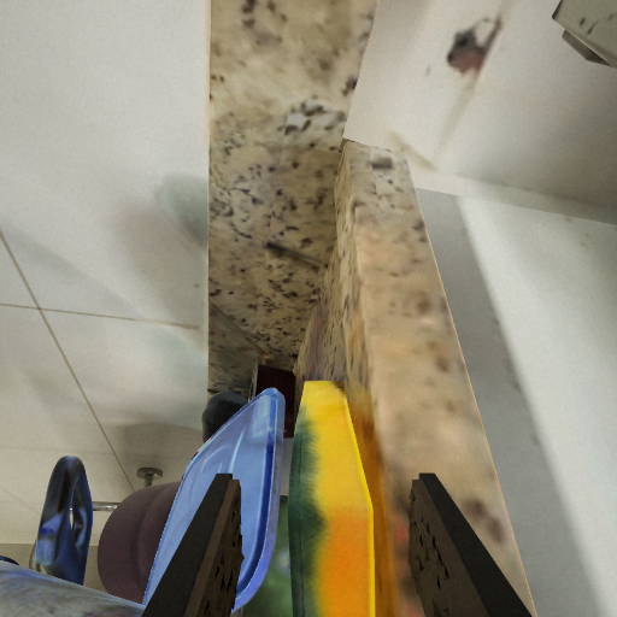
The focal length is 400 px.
The surface at (x=204, y=544) is how far from the camera in cm?
7.7 centimetres

What is the true 3D distance from the surface at (x=286, y=599) to the surface at (x=345, y=491) in cm?
23.0 centimetres

What's the distance from my viewpoint to the surface at (x=188, y=556) in cm?
7.4 centimetres

Between the surface at (x=286, y=599) and the surface at (x=119, y=607), what's closest to the camera?
the surface at (x=119, y=607)

the camera and the surface at (x=357, y=519) more than 20 centimetres apart?
no

The surface at (x=305, y=594) is how far from the camera in cm?
10.2 centimetres

What's the depth to the surface at (x=345, y=491) in cm?
10.6 centimetres

how far away is the surface at (x=188, y=556) from the surface at (x=357, y=519)
I need it in cm.
4.3 centimetres

